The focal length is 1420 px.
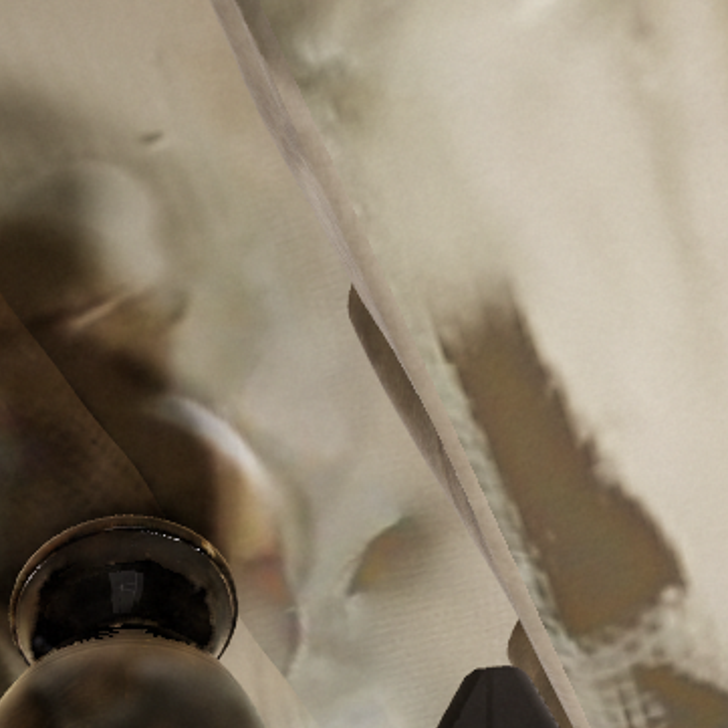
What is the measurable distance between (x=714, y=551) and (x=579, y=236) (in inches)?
1.99

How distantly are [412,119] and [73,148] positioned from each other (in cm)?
30.0

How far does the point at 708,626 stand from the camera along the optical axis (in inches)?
7.64

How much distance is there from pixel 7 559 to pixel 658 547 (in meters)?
0.355

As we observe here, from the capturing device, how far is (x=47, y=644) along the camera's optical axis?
48.7cm

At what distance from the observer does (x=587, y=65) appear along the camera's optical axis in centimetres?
15.6

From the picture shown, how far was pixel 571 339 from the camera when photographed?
0.173 m

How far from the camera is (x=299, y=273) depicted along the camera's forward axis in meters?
0.468

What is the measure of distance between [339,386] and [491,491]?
0.308 m

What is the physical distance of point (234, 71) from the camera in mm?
434

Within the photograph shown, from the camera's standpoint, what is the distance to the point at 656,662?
0.196m

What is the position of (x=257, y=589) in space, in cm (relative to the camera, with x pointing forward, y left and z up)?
(52.5, 3.9, -8.2)

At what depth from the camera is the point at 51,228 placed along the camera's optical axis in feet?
1.475

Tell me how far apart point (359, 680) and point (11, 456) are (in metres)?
0.162

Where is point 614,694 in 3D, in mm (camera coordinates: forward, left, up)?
(200, -35, -47)

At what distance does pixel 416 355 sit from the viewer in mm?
175

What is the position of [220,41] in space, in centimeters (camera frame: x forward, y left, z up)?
(42.9, 4.3, 9.7)

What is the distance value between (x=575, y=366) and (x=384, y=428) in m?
0.327
